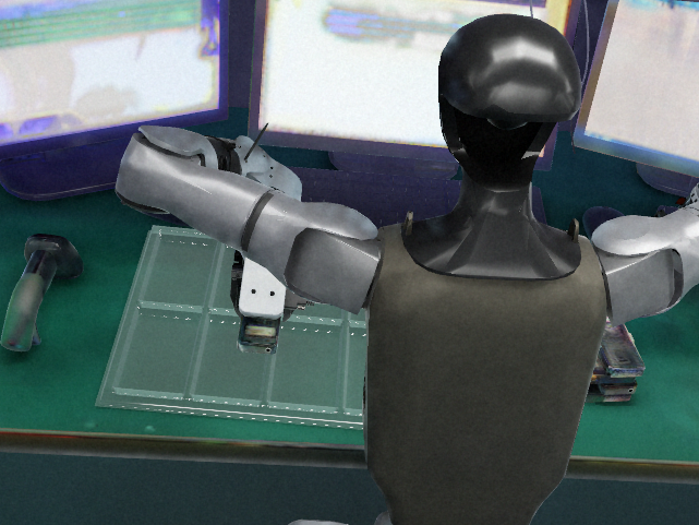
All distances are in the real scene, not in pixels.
Q: What is the direct line distance between pixel (311, 34) and pixel (332, 455)?
A: 58cm
Q: Please give distance of pixel (163, 480) from pixel (89, 322).
A: 84cm
Q: Who is nearer to the camera, pixel (618, 300) or pixel (311, 34)?
A: pixel (618, 300)
Q: Find the distance between pixel (561, 286) and the camera.
A: 92cm
Q: Measure how far pixel (618, 300) and pixel (236, 92) are from each other.
A: 95cm
Q: Can you see whether pixel (89, 322) or pixel (163, 480) is farther from the camera?
A: pixel (163, 480)
Q: Of pixel (236, 92) and pixel (332, 455), which sits deeper in the scene?
A: pixel (236, 92)
